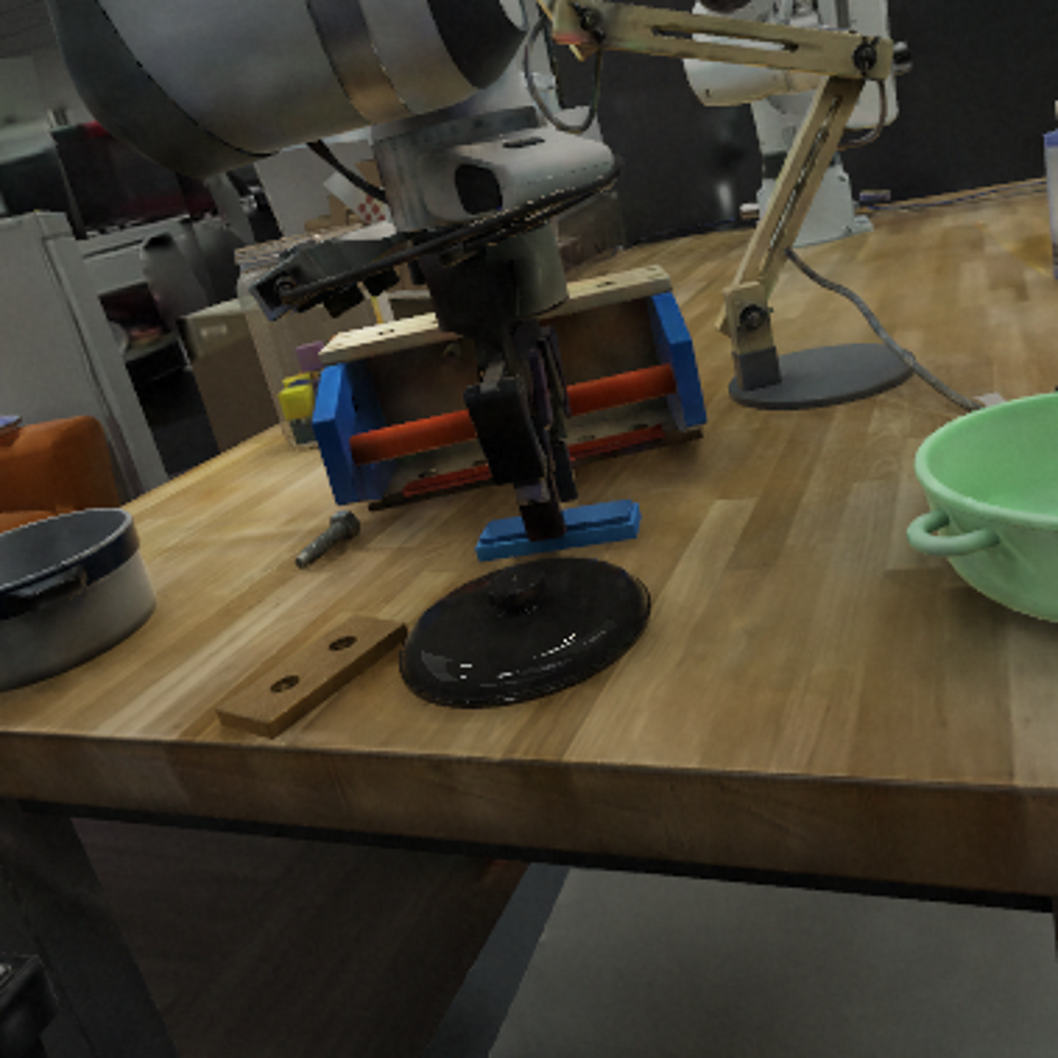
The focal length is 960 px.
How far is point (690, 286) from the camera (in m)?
1.322
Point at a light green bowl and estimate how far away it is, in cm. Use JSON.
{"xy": [997, 495], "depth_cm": 47.9}
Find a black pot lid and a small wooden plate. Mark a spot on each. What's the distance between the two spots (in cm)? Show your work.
Black pot lid: at (470, 635), depth ≈ 44.6 cm
Small wooden plate: at (272, 718), depth ≈ 42.6 cm
Offset in the image plane ≈ 9.1 cm
Depth offset = 44.6 - 42.6 = 2.0 cm
Straight-line distance = √(offset in the image plane² + depth offset²) = √(9.1² + 2.0²) = 9.3 cm
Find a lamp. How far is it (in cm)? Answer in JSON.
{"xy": [805, 51], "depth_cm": 69.9}
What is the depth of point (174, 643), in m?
0.547
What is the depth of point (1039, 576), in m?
0.368
